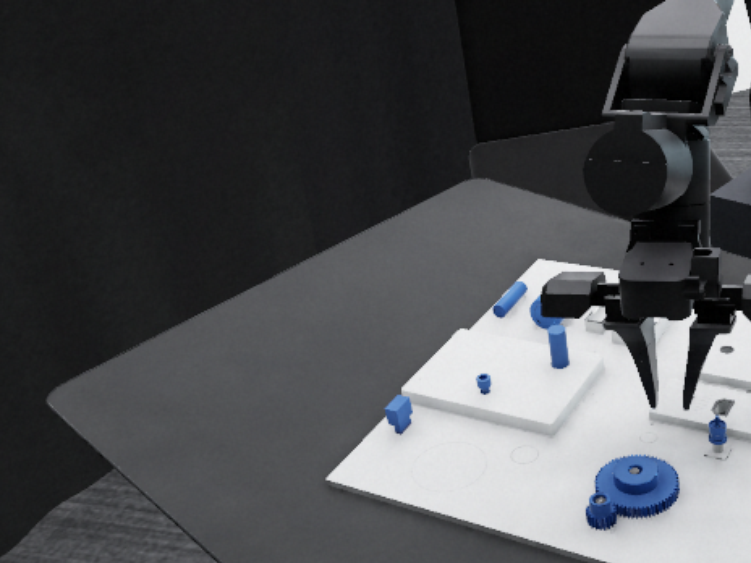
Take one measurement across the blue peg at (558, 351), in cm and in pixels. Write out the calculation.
Physical size ≈ 4.0 cm
Endpoints: (556, 325), (560, 368)
Apparent size = sqrt((560 - 556)^2 + (368 - 325)^2) = 43 px
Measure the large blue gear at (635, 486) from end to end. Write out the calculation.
Physical size ≈ 6.3 cm
Endpoints: (594, 486), (679, 486)
Apparent size = 679 - 594 = 85 px
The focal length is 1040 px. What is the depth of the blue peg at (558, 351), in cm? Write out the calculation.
Depth = focal length * physical size / apparent size = 1040 * 4.0 / 43 = 96.7 cm
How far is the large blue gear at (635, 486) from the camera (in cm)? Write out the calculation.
Depth = focal length * physical size / apparent size = 1040 * 6.3 / 85 = 77.1 cm
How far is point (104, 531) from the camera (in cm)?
200.4
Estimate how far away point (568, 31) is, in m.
2.15
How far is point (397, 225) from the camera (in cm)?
126.2
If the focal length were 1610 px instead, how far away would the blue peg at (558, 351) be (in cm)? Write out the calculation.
Depth = focal length * physical size / apparent size = 1610 * 4.0 / 43 = 149.8 cm
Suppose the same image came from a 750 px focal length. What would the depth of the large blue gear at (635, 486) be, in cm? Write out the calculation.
Depth = focal length * physical size / apparent size = 750 * 6.3 / 85 = 55.6 cm
